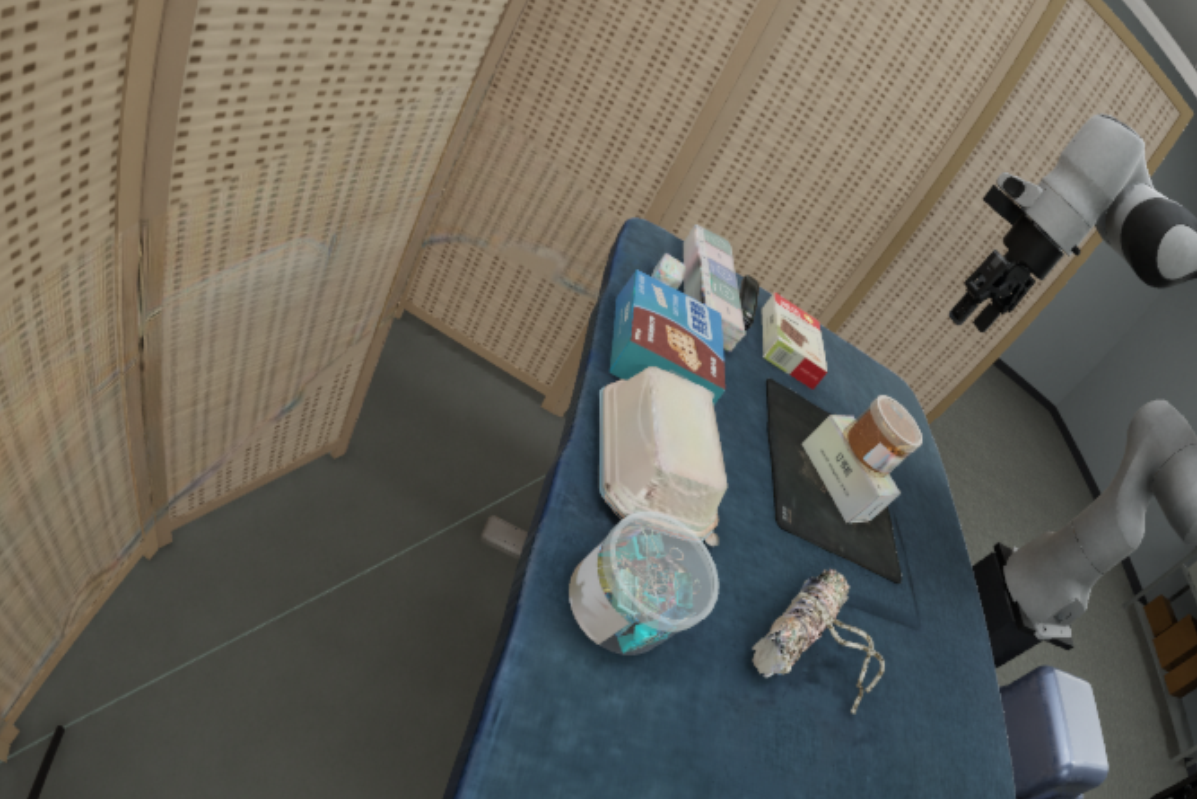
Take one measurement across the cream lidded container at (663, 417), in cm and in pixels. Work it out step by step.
Physical size ≈ 11.6 cm
Opposite edges: (603, 452), (721, 452)
Size in pixels = 721 − 603 = 118 px
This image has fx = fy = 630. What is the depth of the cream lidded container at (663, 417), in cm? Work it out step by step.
Distance from the camera = focal length × physical size / size in pixels = 630 × 11.6 / 118 = 61.9 cm
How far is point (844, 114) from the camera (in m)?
1.16
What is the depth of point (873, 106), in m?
1.14
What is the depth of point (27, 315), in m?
0.45
